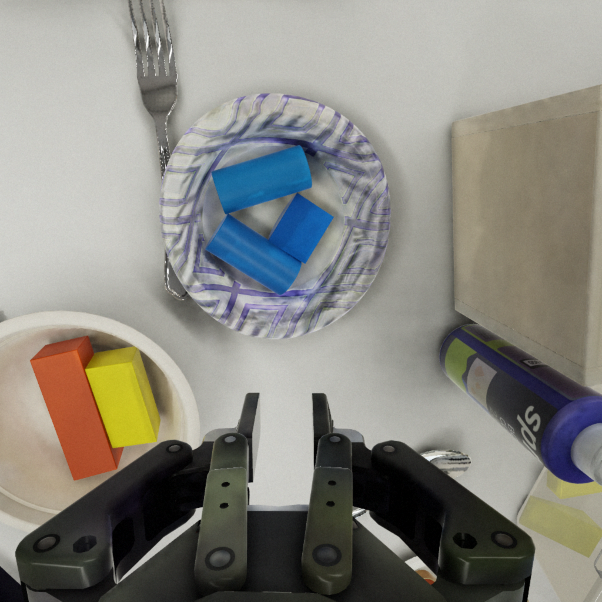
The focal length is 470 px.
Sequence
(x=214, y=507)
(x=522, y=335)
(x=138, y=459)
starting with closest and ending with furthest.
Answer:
(x=214, y=507)
(x=138, y=459)
(x=522, y=335)

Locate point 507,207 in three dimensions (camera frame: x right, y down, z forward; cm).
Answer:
(12.2, -5.5, 27.7)

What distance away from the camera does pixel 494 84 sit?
329 mm

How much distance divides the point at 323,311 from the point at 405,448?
16.3cm

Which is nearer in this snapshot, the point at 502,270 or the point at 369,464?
the point at 369,464

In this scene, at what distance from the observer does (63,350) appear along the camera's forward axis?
0.980 ft

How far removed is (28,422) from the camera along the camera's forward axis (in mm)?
334

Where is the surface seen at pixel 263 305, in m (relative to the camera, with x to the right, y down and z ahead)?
(-0.026, 0.003, 0.325)

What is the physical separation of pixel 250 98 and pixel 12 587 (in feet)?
4.834

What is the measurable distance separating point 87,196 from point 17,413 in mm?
160

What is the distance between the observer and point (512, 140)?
10.31 inches

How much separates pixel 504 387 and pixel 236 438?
7.50 inches

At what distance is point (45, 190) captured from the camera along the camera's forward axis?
0.307m

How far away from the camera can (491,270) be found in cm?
30.4

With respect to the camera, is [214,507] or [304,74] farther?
[304,74]

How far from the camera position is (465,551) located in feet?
0.384

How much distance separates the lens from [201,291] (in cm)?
29.7
